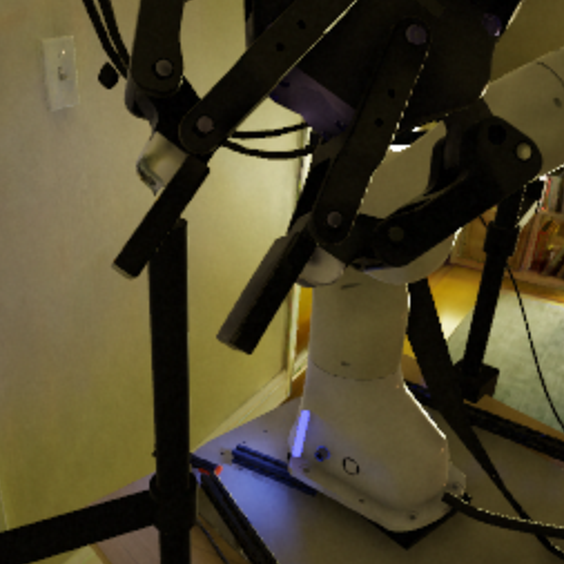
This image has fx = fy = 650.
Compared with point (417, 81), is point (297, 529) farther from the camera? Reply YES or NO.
YES.
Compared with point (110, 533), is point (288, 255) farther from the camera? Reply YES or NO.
NO.
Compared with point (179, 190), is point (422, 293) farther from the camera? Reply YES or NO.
YES.
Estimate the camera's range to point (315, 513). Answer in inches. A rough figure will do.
31 inches.
